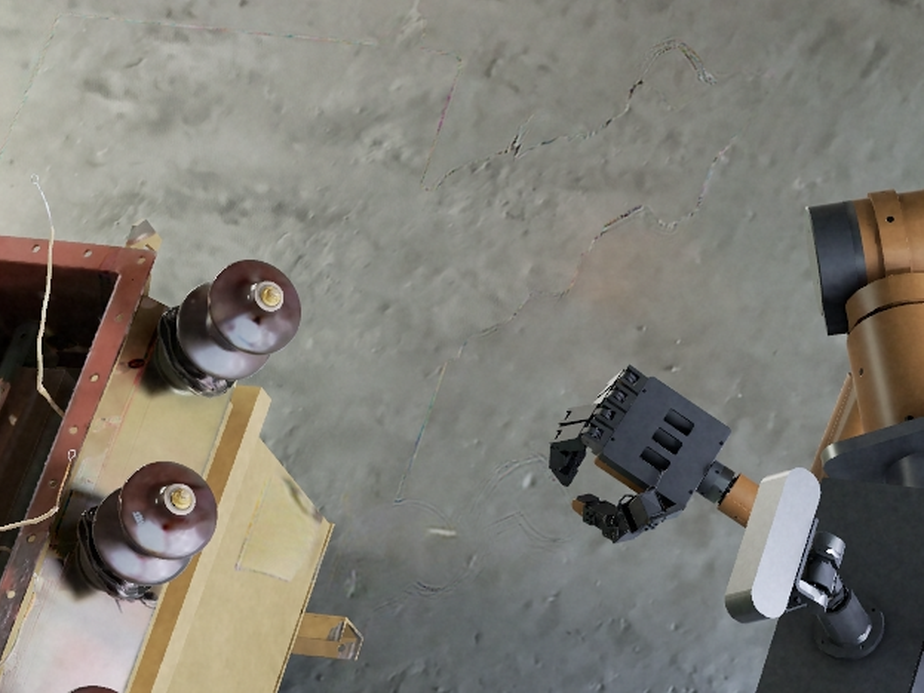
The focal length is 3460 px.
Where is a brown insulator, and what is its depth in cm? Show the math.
Position in the image: (147, 555)
Opposite edges: (109, 568), (201, 477)
Size in the image = sqrt((201 - 109)^2 + (568 - 477)^2) = 129 px
Actual size: about 17.5 cm
Depth = focal length * actual size / size in the image = 3460 * 17.5 / 129 = 469.4 cm
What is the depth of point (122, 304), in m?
4.747
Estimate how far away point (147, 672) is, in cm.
485.7
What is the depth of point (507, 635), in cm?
518.0
